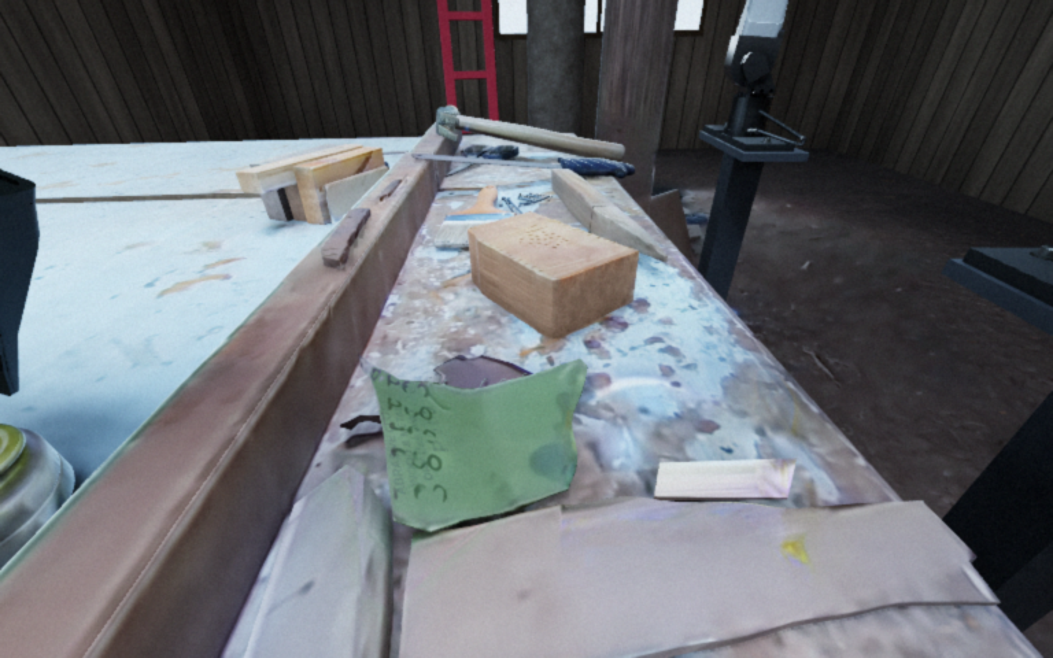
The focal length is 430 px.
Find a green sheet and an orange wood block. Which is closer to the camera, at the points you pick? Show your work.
Green sheet: pixel (524, 436), depth ~ 18.7 cm
Orange wood block: pixel (588, 277), depth ~ 24.9 cm
Compare the depths: 18.7 < 24.9
Answer: green sheet
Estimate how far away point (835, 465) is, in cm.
17.5
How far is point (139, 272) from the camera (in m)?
0.34
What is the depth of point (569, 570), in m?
0.13
